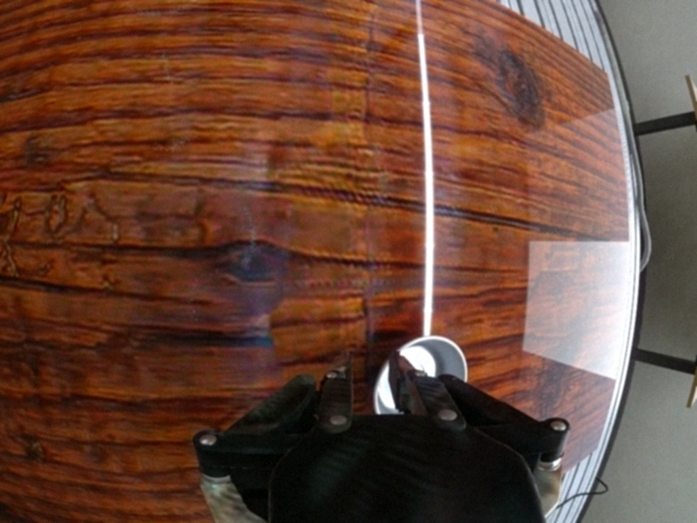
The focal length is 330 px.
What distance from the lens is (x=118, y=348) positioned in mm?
165

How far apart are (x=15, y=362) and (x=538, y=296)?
438 mm

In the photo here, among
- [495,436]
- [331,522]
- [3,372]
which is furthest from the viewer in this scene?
[3,372]

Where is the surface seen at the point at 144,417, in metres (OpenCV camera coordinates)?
(-0.135, 0.103, 0.171)

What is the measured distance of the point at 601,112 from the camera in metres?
0.323

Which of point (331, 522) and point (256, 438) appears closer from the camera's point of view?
point (331, 522)

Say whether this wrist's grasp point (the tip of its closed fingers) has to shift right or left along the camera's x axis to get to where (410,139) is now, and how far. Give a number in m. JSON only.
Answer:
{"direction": "right", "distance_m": 0.032}

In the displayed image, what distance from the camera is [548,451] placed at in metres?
0.076

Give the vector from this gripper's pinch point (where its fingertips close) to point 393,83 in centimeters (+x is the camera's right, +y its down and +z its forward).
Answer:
(2.1, -19.5, 3.3)

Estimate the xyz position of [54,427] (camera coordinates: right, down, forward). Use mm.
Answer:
(-210, 119, 145)

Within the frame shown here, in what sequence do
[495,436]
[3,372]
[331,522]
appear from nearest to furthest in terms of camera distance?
[331,522] → [495,436] → [3,372]

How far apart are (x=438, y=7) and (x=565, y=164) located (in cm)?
20.8

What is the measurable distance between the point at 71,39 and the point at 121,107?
0.086 meters

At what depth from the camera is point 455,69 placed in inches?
9.34

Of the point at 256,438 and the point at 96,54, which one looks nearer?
the point at 256,438

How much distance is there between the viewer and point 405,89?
222 mm

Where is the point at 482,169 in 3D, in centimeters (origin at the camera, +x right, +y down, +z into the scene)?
(11.1, -7.5, 24.7)

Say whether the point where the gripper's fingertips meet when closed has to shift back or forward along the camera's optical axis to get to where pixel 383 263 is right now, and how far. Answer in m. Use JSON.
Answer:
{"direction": "forward", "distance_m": 0.036}

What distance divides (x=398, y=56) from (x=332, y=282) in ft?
0.592

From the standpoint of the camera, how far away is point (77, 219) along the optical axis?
0.504ft

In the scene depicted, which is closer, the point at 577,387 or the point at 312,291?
the point at 312,291

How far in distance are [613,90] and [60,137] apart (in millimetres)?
667

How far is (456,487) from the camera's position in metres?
0.056

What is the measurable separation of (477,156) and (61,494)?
445mm

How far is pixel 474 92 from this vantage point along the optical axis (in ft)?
0.800

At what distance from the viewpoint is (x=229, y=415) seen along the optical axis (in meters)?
0.190

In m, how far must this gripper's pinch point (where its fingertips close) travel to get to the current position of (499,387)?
0.160
